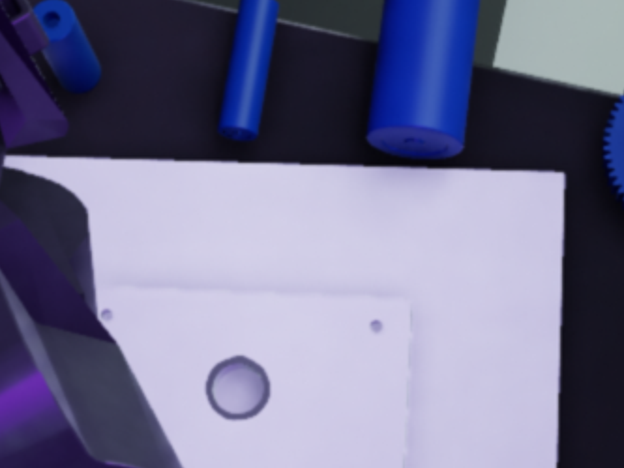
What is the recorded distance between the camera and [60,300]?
0.34 metres

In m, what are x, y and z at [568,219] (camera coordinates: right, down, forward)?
(0.086, -0.005, 0.657)

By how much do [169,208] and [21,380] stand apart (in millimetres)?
363

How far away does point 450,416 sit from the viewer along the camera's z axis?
63.4 centimetres

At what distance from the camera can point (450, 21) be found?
648 mm

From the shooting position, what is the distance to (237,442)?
2.062 ft

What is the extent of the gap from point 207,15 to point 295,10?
58.8cm

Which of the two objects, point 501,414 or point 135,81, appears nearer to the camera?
point 501,414

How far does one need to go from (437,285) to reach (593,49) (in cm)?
63.7

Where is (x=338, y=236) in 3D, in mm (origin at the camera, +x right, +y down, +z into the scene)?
(9, 1, 655)

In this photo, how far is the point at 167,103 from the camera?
0.68 m

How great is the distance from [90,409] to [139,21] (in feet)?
1.26

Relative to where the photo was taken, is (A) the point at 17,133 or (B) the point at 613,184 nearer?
(A) the point at 17,133

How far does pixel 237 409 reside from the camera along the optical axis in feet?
2.10

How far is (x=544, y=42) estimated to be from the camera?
1258 mm

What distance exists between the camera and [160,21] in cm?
69.0

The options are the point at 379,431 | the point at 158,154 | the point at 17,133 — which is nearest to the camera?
the point at 17,133
